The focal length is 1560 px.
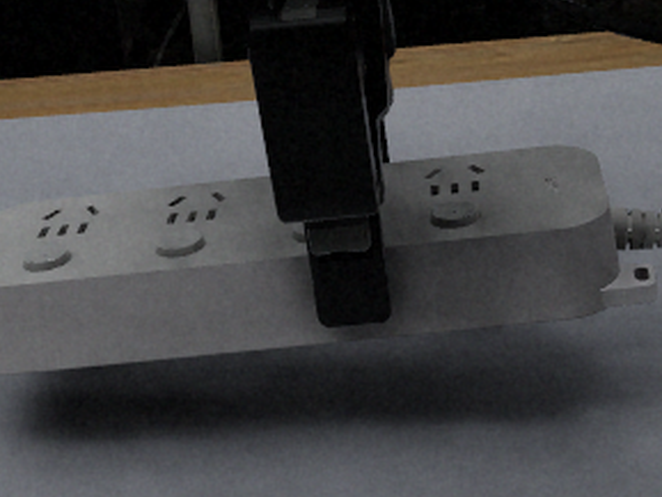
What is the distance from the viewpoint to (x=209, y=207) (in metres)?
0.502

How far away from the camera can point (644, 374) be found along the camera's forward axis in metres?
0.512

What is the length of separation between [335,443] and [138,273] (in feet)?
0.279

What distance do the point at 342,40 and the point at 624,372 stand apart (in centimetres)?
18.1

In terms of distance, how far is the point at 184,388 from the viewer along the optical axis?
529 mm

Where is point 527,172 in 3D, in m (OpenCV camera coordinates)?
(0.062, -0.024, 0.490)

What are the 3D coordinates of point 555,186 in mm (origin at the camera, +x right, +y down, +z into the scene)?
(69, -19, 477)

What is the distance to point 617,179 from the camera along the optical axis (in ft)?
2.086

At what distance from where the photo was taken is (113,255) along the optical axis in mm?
477

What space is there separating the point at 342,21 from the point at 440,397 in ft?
0.539

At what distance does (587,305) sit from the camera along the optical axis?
1.503ft

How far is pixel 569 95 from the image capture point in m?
0.713

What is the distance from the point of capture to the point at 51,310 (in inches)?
18.49
